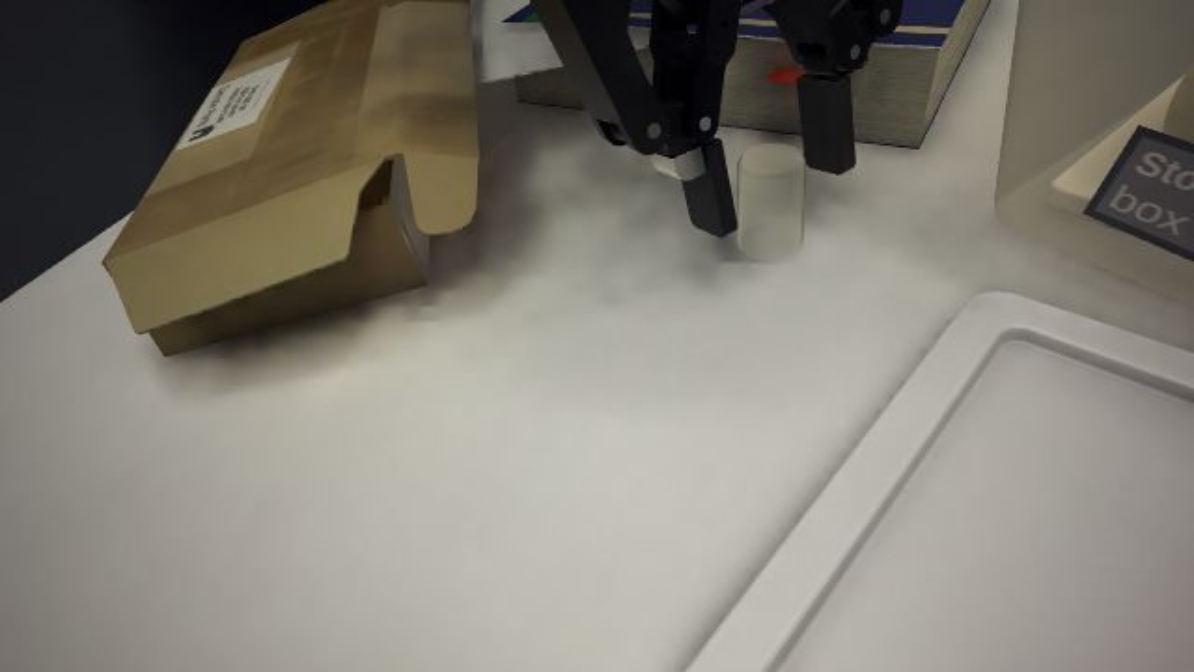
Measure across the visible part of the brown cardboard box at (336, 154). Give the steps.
True span ≈ 15.7 cm
Endpoints: (134, 210), (475, 116)
Span in the image = √((475 - 134)² + (210 - 116)²) = 354 px
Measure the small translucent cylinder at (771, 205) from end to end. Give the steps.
True span ≈ 4.5 cm
Endpoints: (771, 144), (771, 260)
Span in the image = 260 - 144 = 116 px
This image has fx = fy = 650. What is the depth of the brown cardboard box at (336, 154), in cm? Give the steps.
Depth = focal length · true span / span in the image = 650 · 15.7 / 354 = 28.8 cm
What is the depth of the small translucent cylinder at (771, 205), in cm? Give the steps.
Depth = focal length · true span / span in the image = 650 · 4.5 / 116 = 25.2 cm
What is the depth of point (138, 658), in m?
0.189
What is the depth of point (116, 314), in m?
0.320
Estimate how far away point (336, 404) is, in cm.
24.9
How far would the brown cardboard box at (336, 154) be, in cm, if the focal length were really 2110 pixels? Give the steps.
Depth = focal length · true span / span in the image = 2110 · 15.7 / 354 = 93.6 cm
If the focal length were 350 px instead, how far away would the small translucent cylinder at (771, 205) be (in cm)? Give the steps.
Depth = focal length · true span / span in the image = 350 · 4.5 / 116 = 13.6 cm
